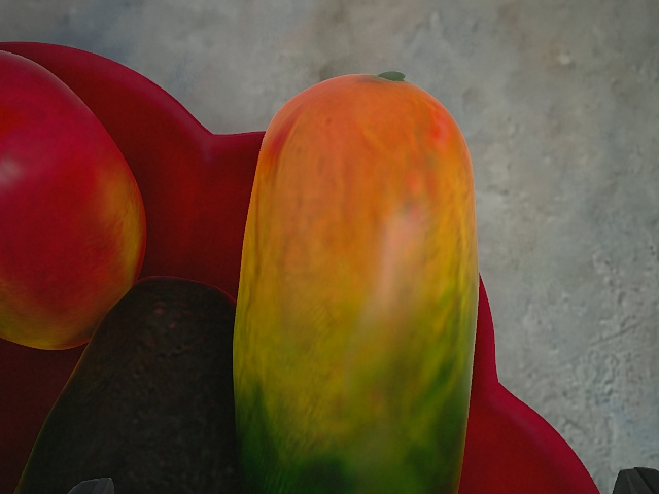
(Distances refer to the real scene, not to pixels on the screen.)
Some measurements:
distance from the spot at pixel (646, 110) to the spot at pixel (118, 466) is roughly 20 centimetres
The photo places the spot at pixel (646, 110) at a depth of 25 centimetres.
The camera depth at the spot at pixel (158, 301) is 17 centimetres.
The nearer to the camera, of the spot at pixel (118, 466) and the spot at pixel (423, 21), is the spot at pixel (118, 466).
The range from the camera to the spot at pixel (18, 102) is 14 centimetres.
The camera is separated from the spot at pixel (78, 431) by 15 centimetres.
